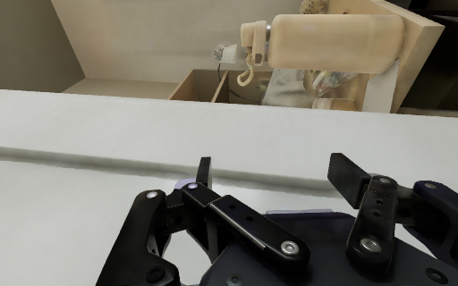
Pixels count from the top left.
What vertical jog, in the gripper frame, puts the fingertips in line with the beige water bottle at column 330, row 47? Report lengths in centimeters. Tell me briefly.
Estimate: 9 cm up.

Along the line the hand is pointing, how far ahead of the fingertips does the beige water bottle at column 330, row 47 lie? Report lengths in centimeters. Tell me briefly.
24 cm along the approach axis.

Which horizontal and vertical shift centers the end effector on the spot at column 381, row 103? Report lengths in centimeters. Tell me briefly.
Slide 25 cm right and 0 cm up.

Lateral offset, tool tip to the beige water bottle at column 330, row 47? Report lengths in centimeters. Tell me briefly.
14 cm right or so.

